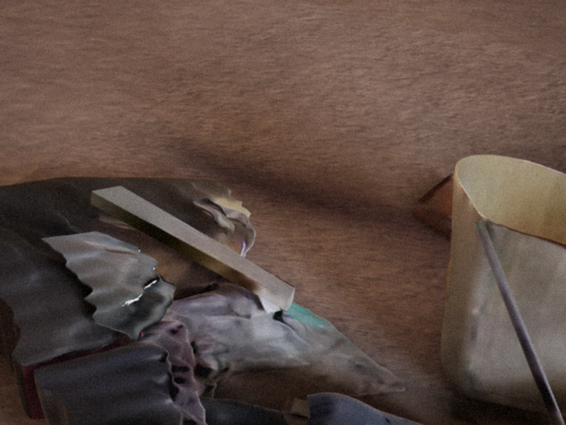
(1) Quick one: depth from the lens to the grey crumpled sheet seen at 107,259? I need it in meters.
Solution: 1.32 m.
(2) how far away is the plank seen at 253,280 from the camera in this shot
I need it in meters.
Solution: 1.38 m.
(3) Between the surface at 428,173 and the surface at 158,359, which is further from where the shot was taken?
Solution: The surface at 428,173.
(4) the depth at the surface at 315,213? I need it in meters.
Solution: 1.75 m.
